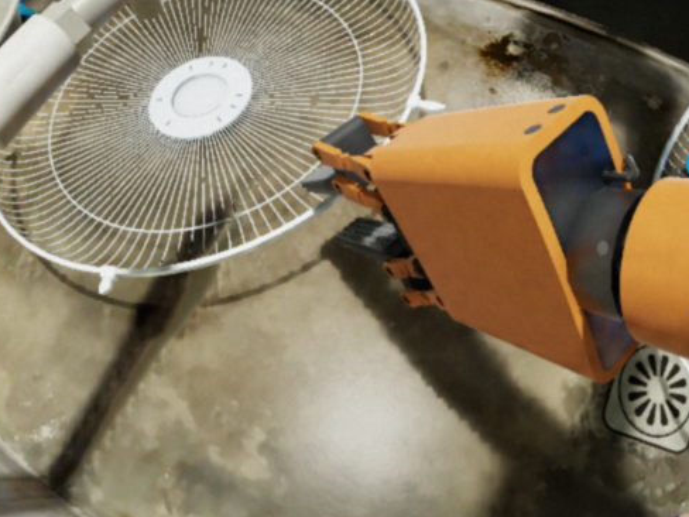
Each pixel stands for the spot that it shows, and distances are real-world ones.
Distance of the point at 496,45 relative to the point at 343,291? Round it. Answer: 31 cm
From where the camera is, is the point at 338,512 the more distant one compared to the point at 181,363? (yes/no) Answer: no
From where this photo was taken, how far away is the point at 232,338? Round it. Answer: 37 cm
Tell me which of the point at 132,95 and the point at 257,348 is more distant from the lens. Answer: the point at 132,95
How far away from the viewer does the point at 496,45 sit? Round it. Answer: 48 cm
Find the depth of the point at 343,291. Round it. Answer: 38 cm
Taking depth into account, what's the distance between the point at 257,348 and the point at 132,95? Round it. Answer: 31 cm
